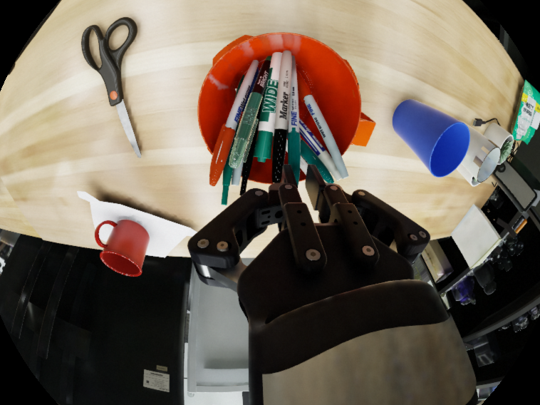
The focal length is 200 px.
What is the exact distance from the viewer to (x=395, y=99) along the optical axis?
212mm

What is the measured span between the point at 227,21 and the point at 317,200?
0.199 metres

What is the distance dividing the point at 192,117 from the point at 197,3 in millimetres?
137

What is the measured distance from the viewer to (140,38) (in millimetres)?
136

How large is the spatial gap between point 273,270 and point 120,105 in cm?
25.5

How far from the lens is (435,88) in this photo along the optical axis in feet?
0.632

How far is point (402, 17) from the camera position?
130mm

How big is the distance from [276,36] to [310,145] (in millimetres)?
102

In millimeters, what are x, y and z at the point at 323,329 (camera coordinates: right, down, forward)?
(12, 29, 38)

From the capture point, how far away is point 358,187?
1.047 feet

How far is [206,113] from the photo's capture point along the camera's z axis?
0.515ft

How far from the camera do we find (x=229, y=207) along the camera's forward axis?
0.106 m

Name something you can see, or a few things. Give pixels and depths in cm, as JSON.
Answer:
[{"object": "dark red mug", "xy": [121, 239], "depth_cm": 27.8}, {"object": "white paper", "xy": [163, 234], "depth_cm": 35.0}, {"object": "black scissors", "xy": [111, 82], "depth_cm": 15.2}, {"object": "blue cup", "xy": [449, 135], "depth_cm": 18.3}]

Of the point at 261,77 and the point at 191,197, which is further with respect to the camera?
the point at 191,197

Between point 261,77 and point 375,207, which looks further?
point 261,77

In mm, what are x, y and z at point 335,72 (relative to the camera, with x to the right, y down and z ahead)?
(59, -117, 148)

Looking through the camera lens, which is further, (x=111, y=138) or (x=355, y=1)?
(x=111, y=138)

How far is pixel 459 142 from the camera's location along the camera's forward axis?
16.9cm
